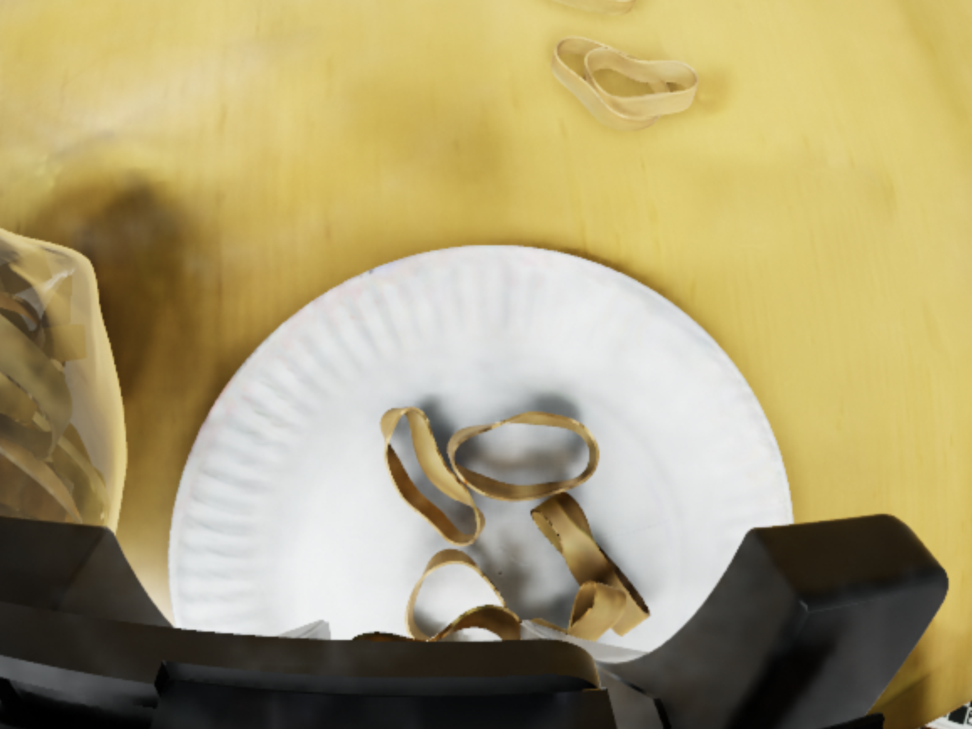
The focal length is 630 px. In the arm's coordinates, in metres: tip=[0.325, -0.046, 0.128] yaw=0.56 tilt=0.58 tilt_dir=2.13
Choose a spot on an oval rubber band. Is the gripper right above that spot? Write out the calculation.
Oval rubber band: at (487, 482)
Where the gripper would land: (418, 590)
Offset right in the picture ≈ 0.023 m
Offset up in the picture ≈ 0.037 m
Picture right, in the arm's axes = (cos(yaw), sin(yaw)) = (cos(0.56), sin(0.56)) = (0.847, 0.531)
Picture up, in the arm's axes = (-sin(yaw), cos(yaw)) = (-0.531, 0.847)
Move = offset right * picture right + offset up * picture up = 0.023 * (0.847, 0.531) + 0.037 * (-0.531, 0.847) = (0.000, 0.044) m
Target = tip + move = (0.325, -0.046) + (0.000, 0.044) = (0.325, -0.002) m
Length of the move = sqrt(0.000^2 + 0.044^2) = 0.044 m
Lined up (within 0.02 m)? 0.044 >= 0.02, so no
